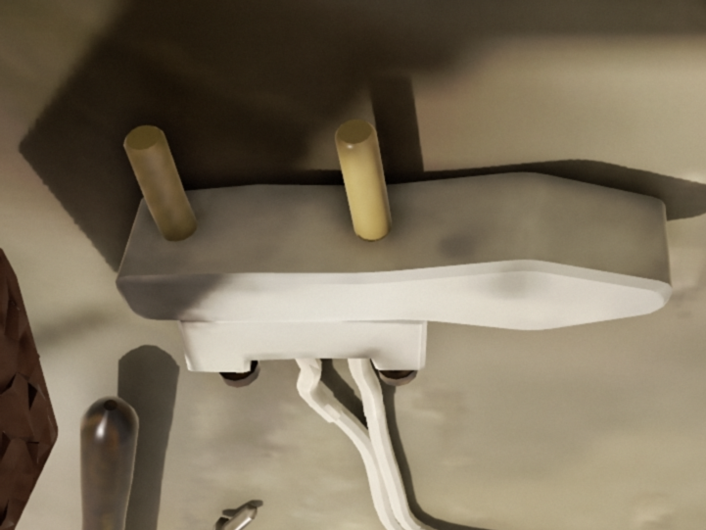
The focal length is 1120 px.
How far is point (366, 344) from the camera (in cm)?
12.6
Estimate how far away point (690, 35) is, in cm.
10.5
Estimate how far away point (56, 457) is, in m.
0.179
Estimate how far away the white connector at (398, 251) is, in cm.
11.7
